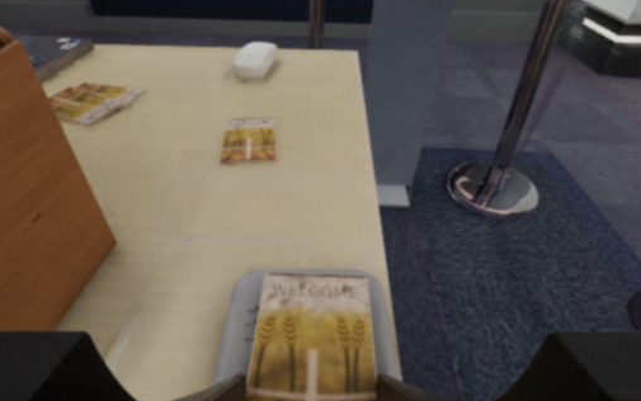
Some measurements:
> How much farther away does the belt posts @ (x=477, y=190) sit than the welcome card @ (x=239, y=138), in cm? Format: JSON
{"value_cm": 111.1}
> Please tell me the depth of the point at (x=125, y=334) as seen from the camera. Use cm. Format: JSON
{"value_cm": 21.2}
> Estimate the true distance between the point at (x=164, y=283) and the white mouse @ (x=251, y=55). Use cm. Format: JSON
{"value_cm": 35.1}
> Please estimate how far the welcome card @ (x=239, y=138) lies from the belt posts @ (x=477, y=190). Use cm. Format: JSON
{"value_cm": 132.0}
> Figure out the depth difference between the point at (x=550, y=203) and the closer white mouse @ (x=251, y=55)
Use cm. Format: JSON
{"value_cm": 100.0}
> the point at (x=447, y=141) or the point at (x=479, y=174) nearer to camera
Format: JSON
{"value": "point at (x=479, y=174)"}
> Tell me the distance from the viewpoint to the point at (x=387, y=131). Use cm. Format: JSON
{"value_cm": 136.9}
